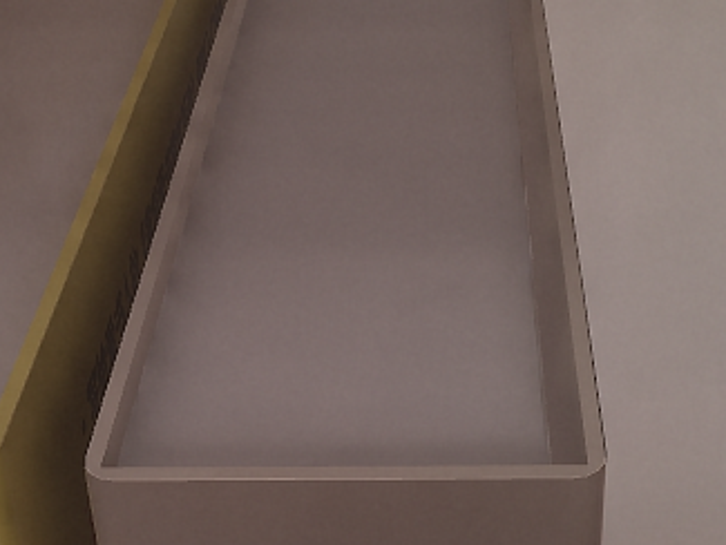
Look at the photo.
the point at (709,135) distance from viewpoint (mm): 402
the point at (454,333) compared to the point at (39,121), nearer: point at (454,333)
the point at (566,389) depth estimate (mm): 146
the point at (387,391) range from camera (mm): 138
